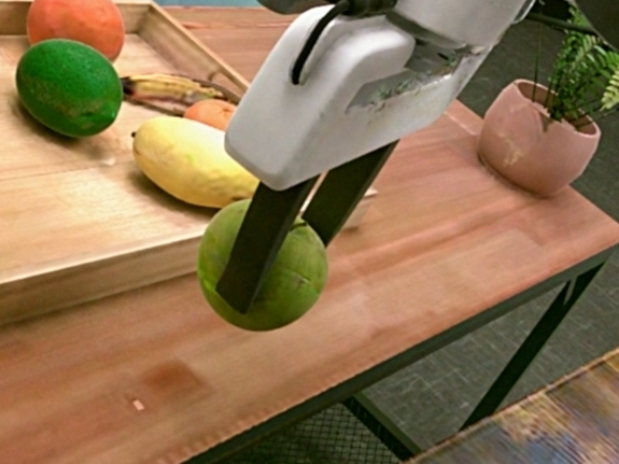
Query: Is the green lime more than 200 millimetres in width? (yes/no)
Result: no
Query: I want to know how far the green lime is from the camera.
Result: 802 millimetres
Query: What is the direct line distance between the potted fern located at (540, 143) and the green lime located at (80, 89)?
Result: 545 millimetres
